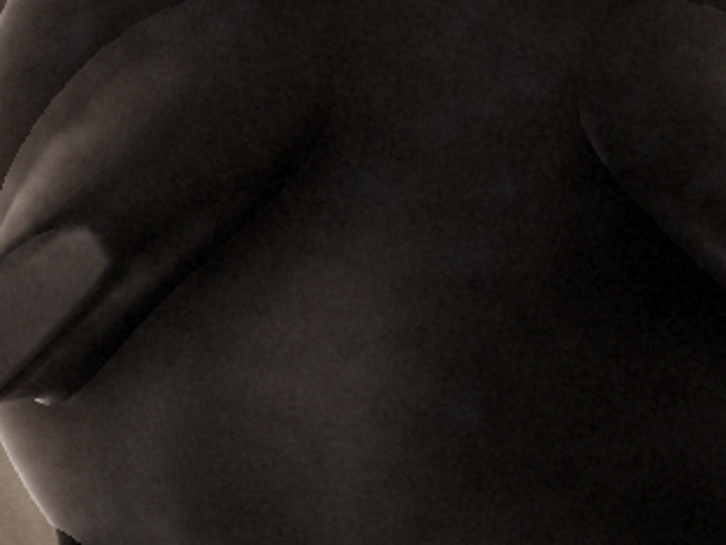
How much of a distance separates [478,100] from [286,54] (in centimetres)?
1.5

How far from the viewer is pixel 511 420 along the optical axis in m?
0.076

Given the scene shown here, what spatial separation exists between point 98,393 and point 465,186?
3.8 centimetres

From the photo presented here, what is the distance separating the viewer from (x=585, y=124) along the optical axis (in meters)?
0.075

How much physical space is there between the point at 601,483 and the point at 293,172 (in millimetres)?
36

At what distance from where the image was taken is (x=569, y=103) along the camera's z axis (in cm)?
7.5

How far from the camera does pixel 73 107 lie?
0.085 meters

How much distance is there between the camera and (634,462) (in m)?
0.079

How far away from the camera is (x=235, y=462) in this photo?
0.082 metres

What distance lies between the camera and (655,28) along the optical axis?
0.250 feet

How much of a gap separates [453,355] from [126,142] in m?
0.028

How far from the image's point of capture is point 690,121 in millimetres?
69

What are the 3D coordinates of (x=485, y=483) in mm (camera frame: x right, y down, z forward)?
(10, 18, 78)

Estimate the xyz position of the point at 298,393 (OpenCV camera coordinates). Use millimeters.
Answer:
(-5, 10, 78)
